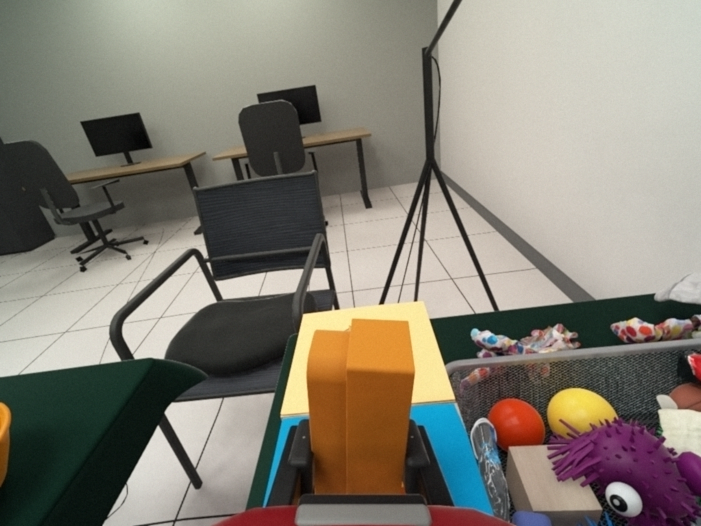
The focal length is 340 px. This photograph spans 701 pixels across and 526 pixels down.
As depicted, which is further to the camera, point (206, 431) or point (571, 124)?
point (571, 124)

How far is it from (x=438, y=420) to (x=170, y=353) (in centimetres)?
97.1

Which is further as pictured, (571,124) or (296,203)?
(571,124)

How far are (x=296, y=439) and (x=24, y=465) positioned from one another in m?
0.498

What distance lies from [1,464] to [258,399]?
1.118 metres

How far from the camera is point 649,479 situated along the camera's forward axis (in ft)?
0.821

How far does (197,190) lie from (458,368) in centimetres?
114.1

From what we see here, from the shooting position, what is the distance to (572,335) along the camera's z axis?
0.423 meters

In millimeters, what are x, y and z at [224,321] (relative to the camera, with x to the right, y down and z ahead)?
(-400, 186, 1083)

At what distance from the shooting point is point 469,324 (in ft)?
1.783

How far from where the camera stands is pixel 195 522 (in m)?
1.034

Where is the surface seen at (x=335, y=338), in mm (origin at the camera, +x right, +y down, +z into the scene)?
(-6, 31, 138)

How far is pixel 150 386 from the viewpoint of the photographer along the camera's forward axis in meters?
0.557

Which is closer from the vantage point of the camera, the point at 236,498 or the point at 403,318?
the point at 403,318

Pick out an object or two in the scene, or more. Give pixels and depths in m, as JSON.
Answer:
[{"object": "mesh bin", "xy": [544, 359], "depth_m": 0.360}, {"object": "orange toy block", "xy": [348, 409], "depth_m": 0.131}, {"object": "purple spiky toy", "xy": [658, 484], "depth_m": 0.249}]

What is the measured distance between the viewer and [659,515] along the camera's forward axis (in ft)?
0.832

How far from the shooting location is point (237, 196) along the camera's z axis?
1243 mm

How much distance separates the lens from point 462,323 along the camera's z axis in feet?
1.801
